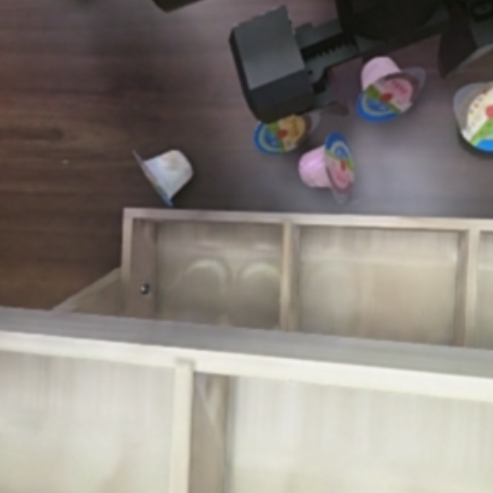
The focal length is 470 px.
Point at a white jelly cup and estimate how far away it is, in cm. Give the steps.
Position in the image: (167, 180)
Opposite edges: (149, 180), (183, 157)
Size in the image = √((183 - 149)² + (180 - 157)²) = 41 px
Actual size ≈ 3.4 cm
Distance from the camera = focal length · actual size / size in the image = 470 · 3.4 / 41 = 39.0 cm
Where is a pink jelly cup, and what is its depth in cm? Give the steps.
Position in the image: (392, 85)
Opposite edges: (380, 121), (396, 67)
Size in the image = √((396 - 380)² + (121 - 67)²) = 56 px
Actual size ≈ 4.4 cm
Distance from the camera = focal length · actual size / size in the image = 470 · 4.4 / 56 = 36.9 cm
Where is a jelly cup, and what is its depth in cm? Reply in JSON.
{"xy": [483, 108], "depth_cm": 33.7}
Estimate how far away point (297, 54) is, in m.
0.26
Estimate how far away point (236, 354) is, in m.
0.17
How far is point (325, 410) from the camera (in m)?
0.21
